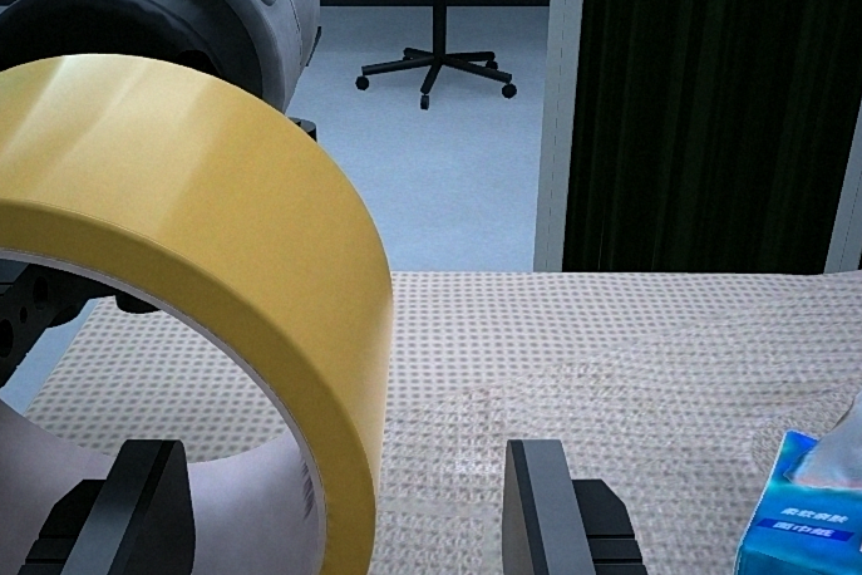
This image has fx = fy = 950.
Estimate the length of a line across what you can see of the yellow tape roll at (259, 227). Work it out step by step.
Physical size: about 7.9 cm
Edges: (15, 66), (377, 507)
Apparent size = sqrt((377 - 15)^2 + (507 - 66)^2) = 571 px
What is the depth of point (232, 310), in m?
0.103
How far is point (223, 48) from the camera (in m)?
0.262
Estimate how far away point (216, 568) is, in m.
0.153
